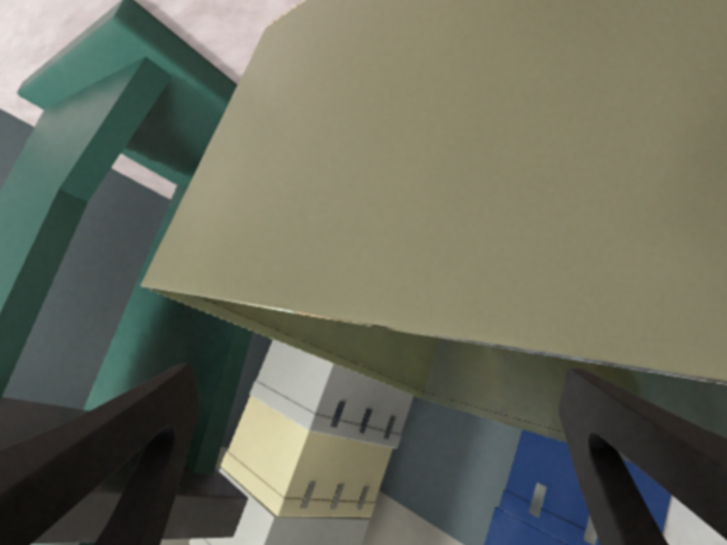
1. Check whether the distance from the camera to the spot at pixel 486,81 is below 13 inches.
Yes.
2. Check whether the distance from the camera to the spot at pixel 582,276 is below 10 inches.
Yes.
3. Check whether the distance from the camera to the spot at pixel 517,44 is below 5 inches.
No.
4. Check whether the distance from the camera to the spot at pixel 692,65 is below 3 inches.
No.
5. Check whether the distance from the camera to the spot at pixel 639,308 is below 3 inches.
No.
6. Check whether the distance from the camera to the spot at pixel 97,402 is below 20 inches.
No.
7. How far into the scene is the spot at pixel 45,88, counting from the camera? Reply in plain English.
About 42.5 inches from the camera.
